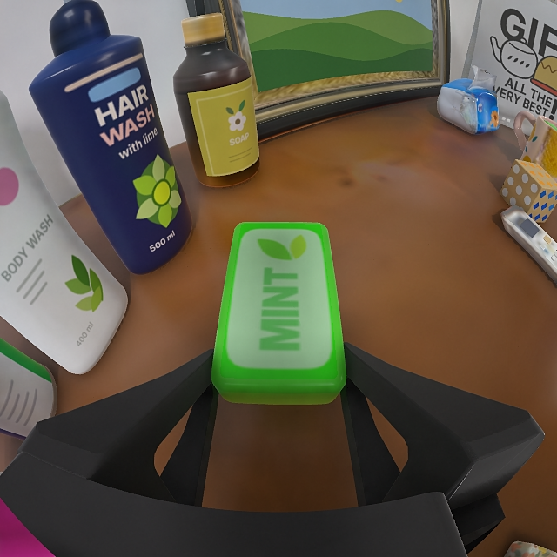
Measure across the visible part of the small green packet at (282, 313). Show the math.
Physical size: about 4.6 cm
Endpoints: (219, 313), (340, 313)
Size in pixels = 340 - 219 = 121 px
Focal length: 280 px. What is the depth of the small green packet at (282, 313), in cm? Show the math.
Distance from the camera = focal length * physical size / size in pixels = 280 * 4.6 / 121 = 10.6 cm
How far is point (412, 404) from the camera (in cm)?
4.7
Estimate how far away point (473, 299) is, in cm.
18.7
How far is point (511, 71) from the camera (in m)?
0.339
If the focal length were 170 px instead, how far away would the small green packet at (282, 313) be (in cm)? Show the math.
Distance from the camera = focal length * physical size / size in pixels = 170 * 4.6 / 121 = 6.5 cm
